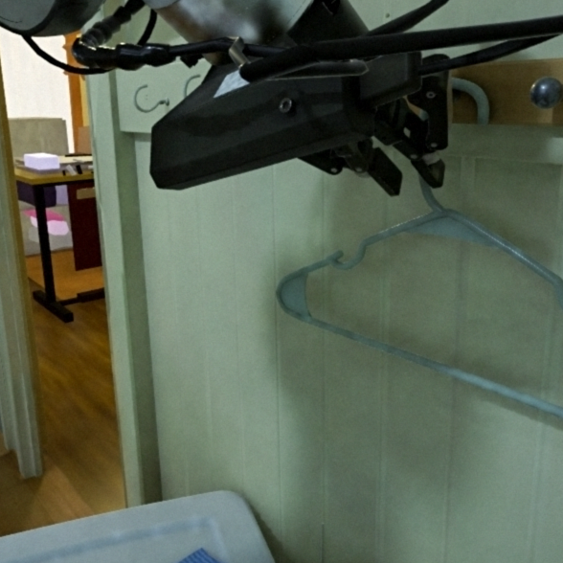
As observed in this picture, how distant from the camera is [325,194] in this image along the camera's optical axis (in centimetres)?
61.1

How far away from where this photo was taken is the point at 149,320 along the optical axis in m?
1.007

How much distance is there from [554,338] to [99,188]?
0.759 meters

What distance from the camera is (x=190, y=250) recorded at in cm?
85.4

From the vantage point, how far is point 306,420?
0.716 metres

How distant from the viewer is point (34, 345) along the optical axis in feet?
6.154

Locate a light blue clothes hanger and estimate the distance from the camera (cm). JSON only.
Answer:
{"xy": [285, 289], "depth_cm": 62.1}

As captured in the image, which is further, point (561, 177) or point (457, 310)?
point (457, 310)

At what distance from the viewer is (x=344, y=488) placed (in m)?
0.686

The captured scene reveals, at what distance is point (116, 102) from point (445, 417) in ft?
2.163

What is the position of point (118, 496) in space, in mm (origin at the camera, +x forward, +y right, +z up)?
(1811, -488, -640)

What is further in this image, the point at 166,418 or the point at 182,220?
the point at 166,418

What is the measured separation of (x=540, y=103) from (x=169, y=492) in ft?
3.092

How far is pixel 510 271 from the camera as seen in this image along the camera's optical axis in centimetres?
46.5

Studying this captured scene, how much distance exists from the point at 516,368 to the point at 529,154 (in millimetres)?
174

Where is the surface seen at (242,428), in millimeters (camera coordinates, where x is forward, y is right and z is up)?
(837, -54, -204)

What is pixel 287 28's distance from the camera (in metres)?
0.291

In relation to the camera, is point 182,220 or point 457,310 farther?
point 182,220
